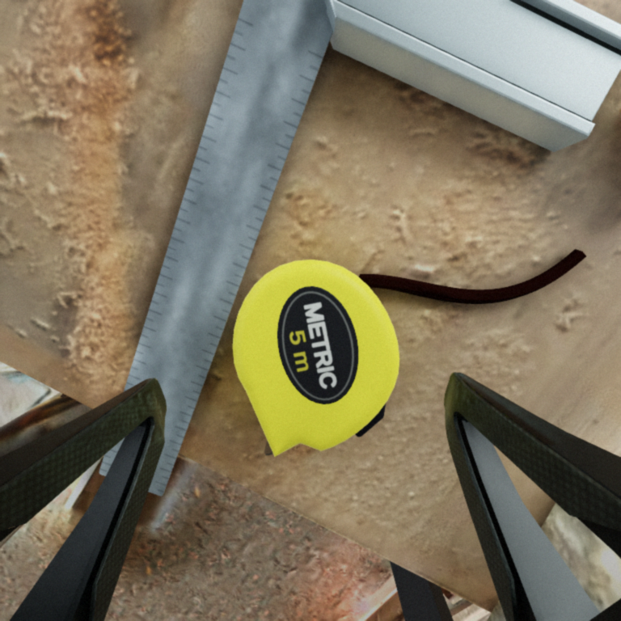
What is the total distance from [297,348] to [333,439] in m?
0.046

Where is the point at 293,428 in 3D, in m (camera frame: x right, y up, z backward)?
(-0.008, -0.053, -0.133)

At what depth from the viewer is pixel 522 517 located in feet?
0.248

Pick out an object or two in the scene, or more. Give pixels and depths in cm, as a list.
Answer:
- yellow tape measure (307,319): 12.4 cm

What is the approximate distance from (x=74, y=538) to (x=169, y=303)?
0.335 ft

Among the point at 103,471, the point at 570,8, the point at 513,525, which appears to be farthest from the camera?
the point at 103,471

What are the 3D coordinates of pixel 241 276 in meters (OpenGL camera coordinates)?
(-0.035, 0.017, -0.151)

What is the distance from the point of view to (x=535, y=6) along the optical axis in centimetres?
12.0

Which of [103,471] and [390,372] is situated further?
[103,471]

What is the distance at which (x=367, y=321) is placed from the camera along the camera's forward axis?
0.125m

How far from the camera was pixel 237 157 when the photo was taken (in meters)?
0.140

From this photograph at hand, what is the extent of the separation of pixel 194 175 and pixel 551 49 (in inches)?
6.41

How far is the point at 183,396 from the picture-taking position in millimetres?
166

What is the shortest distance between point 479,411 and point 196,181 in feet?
0.486

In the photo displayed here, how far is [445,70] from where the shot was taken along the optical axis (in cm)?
12.3

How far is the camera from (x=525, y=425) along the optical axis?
0.217ft

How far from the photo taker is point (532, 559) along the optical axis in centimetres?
7.0

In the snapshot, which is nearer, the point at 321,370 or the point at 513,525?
the point at 513,525
